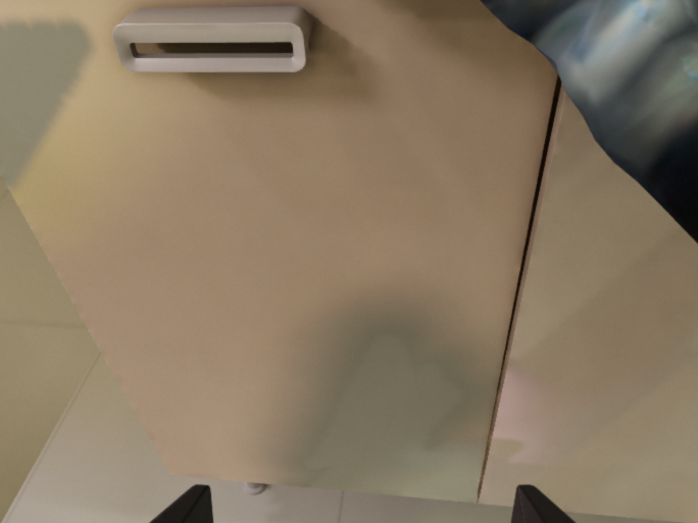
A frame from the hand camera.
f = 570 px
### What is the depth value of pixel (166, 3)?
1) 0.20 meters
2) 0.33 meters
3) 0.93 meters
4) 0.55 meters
2

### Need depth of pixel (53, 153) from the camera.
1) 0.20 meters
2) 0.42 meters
2

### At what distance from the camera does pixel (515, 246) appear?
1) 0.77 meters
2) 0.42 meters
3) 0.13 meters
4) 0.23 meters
2

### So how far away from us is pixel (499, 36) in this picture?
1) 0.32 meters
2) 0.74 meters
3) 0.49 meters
1

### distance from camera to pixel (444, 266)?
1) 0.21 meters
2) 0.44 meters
2

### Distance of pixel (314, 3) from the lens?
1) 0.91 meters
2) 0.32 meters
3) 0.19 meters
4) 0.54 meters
2

